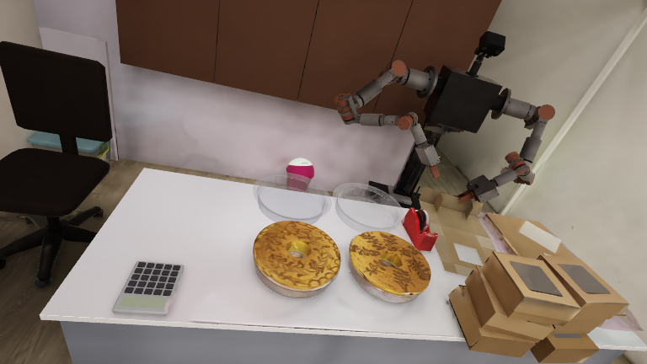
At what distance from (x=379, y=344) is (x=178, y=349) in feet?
1.840

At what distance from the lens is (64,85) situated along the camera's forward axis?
1485 mm

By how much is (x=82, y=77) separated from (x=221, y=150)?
1.168m

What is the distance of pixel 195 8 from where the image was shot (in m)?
1.762

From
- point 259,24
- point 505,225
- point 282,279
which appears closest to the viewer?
point 282,279

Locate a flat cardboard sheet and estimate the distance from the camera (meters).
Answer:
(529, 248), 1.321 meters

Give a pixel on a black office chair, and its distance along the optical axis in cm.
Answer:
[25, 186], 139.8 cm

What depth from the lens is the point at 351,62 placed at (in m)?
2.012

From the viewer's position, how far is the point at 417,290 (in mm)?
928

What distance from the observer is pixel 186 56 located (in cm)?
189.6

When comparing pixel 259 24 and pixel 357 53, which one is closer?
pixel 259 24

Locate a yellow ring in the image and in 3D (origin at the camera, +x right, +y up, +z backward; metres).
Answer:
[288, 274], at (-0.095, -0.251, -0.851)

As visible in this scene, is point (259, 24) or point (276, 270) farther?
point (259, 24)

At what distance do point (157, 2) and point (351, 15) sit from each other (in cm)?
109.0

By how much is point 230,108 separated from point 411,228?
1.732m

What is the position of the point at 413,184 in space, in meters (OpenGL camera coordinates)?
(0.658, -0.015, -2.297)

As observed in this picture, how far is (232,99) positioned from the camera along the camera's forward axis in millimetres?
2355

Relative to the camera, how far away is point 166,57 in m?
1.887

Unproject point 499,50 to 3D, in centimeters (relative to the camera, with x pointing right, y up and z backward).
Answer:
(87.6, 65.0, -155.5)

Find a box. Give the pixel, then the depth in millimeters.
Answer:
(534, 286), 817 millimeters

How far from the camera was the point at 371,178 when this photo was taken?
9.462 feet
